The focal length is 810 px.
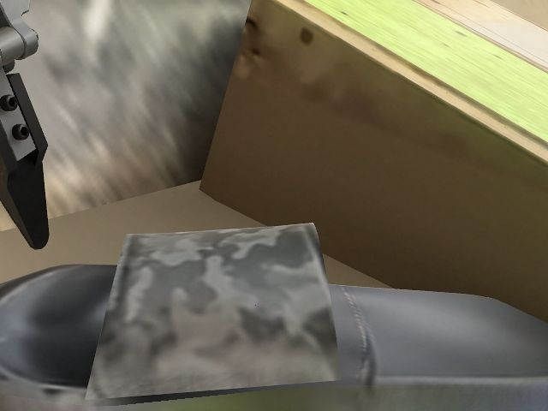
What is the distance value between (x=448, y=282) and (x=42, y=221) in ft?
0.814

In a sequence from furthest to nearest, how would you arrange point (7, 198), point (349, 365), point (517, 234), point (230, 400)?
point (517, 234), point (349, 365), point (230, 400), point (7, 198)

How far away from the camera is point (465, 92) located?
1.472 feet

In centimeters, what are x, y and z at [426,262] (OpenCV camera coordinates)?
(8.6, 3.2, 45.7)

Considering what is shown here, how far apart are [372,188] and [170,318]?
20.2cm

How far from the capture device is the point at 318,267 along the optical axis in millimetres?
329

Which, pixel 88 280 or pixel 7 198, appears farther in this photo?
pixel 88 280

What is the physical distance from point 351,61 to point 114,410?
0.253 m

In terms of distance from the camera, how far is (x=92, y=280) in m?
0.370

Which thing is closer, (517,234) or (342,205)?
(517,234)

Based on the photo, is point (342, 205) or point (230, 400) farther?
point (342, 205)

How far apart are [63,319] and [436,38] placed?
322mm

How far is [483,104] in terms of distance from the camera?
0.441 metres

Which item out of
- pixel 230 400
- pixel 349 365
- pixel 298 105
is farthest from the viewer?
pixel 298 105

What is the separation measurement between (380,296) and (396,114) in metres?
0.106

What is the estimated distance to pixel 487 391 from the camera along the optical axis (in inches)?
14.03

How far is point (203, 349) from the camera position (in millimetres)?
299

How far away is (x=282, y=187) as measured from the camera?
512 mm

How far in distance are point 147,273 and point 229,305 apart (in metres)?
0.035

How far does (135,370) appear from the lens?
289 millimetres

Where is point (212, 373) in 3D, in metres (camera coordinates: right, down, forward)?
(-0.023, 0.062, 0.301)

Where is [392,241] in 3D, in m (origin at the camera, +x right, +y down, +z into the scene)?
(0.068, 0.020, 0.468)

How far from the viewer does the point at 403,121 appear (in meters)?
0.450
